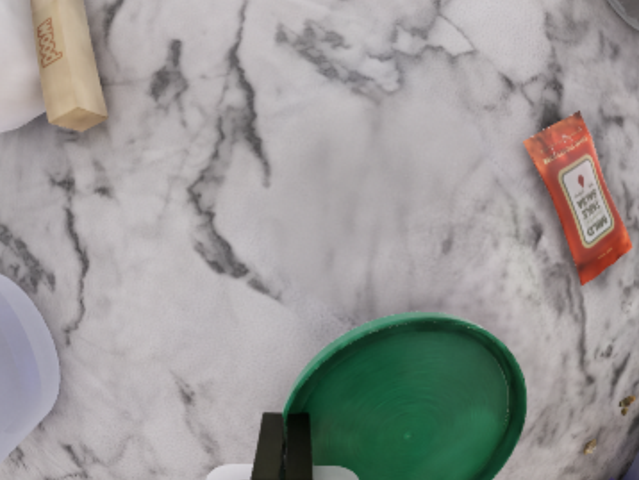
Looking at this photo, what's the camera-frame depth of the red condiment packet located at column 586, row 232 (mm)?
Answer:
146
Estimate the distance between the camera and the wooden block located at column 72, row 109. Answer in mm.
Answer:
123
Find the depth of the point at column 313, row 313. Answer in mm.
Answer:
157
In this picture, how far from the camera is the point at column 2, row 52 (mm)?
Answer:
99
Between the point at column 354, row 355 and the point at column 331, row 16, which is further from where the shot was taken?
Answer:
point at column 331, row 16
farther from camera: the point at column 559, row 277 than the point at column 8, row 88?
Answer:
yes
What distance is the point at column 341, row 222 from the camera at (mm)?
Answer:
153
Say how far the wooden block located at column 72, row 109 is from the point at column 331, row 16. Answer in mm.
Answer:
107
